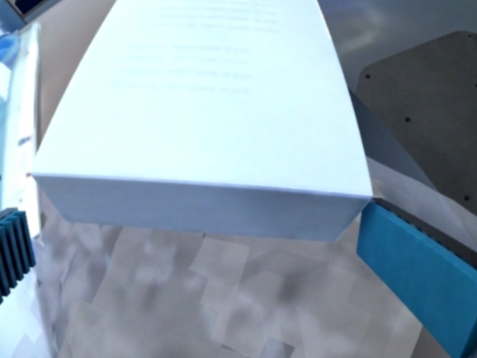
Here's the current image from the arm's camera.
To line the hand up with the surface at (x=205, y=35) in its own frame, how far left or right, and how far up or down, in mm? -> The gripper should go 4 millimeters to the right and 58 millimeters up.
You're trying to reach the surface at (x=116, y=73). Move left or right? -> It's left for the surface at (x=116, y=73).
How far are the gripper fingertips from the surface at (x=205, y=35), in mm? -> Estimated at 70 millimeters.
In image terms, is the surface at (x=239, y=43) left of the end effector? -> No.
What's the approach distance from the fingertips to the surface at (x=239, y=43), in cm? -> Looks like 4 centimeters.
